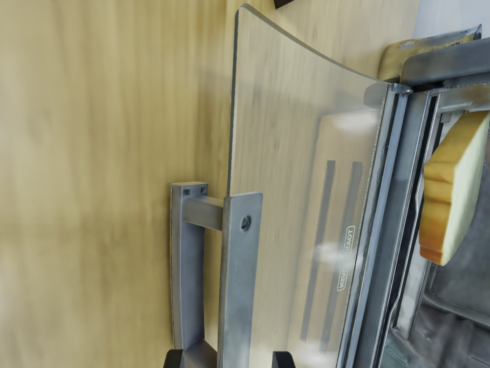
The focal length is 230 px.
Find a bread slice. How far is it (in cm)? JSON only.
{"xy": [450, 217], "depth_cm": 19.5}
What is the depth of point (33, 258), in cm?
10.9
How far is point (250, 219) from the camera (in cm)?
11.2
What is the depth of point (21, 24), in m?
0.09
